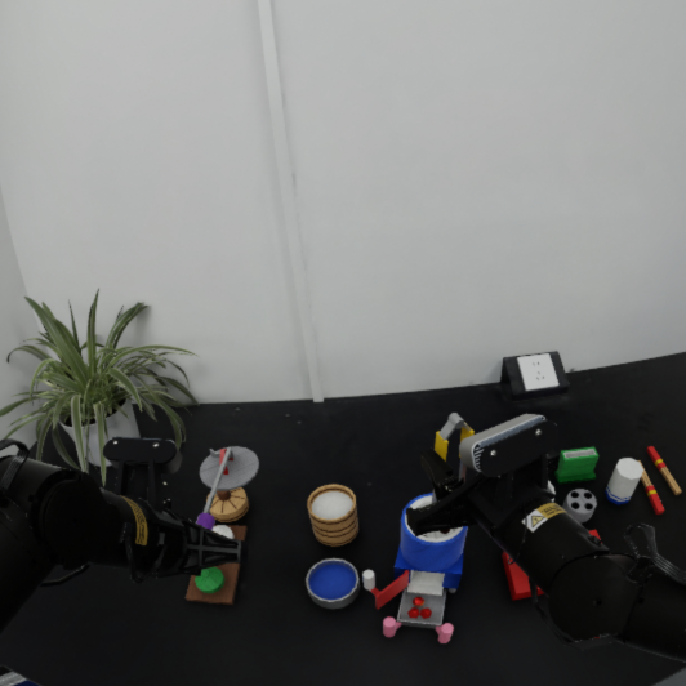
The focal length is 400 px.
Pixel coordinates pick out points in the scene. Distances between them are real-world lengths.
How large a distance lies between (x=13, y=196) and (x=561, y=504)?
4.446 ft

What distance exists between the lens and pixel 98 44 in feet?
1.82

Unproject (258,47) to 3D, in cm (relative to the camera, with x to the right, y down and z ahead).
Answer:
(-15.7, -55.0, 58.5)

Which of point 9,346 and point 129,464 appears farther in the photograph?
point 9,346

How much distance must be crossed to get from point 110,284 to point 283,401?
1.642 ft

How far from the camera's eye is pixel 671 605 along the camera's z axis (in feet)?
0.45

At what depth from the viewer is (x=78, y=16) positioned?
0.51 meters

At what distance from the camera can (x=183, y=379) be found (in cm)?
92.5

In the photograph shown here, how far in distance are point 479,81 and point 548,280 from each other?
44.7 cm

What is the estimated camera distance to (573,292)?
80.4cm

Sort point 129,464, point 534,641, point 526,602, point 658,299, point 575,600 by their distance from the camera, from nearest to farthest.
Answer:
point 575,600
point 129,464
point 534,641
point 526,602
point 658,299

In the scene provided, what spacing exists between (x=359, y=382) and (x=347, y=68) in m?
0.67

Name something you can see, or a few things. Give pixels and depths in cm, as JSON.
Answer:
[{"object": "water pot", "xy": [326, 592], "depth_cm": 47.7}, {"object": "stove", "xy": [444, 565], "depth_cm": 44.3}, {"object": "power outlet box", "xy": [522, 386], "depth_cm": 83.3}, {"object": "ash pan", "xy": [436, 618], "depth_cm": 43.6}, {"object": "banded wooden container", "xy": [332, 512], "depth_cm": 55.9}, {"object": "green potted plant", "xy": [101, 419], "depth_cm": 62.4}]

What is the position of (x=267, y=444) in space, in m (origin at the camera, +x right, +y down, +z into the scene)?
(-0.157, 0.213, 0.805)

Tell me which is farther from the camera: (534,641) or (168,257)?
(168,257)

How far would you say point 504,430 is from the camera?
0.900 feet

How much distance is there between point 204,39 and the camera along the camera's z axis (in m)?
0.57

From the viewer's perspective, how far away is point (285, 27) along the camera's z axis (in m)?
0.57
